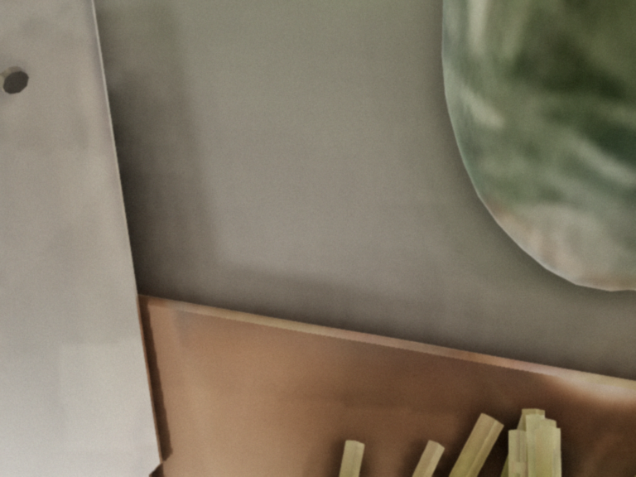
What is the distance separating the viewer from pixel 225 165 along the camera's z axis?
0.169 metres

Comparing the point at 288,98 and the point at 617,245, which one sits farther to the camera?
the point at 288,98

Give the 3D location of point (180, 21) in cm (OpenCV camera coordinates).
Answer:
(-3.3, -5.2, 17.6)

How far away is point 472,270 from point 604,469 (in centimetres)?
5.1

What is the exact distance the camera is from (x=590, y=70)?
0.374 ft

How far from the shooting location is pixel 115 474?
126 mm

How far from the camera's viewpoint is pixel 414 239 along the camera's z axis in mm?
166

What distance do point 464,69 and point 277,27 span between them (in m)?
0.059

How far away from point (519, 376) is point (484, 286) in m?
0.033

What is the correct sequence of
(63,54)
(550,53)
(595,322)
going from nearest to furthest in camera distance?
(550,53), (63,54), (595,322)

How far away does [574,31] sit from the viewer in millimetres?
113

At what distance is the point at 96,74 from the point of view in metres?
0.143

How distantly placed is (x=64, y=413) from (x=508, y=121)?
93mm

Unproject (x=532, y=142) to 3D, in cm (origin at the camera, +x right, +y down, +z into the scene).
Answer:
(3.7, -1.6, 12.5)

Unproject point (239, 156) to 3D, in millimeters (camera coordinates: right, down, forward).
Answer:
(-18, -19, 169)

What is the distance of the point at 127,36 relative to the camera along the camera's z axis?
0.175 m

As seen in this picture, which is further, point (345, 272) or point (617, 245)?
point (345, 272)

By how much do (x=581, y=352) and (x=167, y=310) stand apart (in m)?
0.091

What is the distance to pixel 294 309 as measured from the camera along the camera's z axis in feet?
0.534

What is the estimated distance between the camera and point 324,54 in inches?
6.88

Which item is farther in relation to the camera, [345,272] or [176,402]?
[345,272]

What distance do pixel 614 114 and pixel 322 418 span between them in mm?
72

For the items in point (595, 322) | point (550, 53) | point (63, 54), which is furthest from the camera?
point (595, 322)
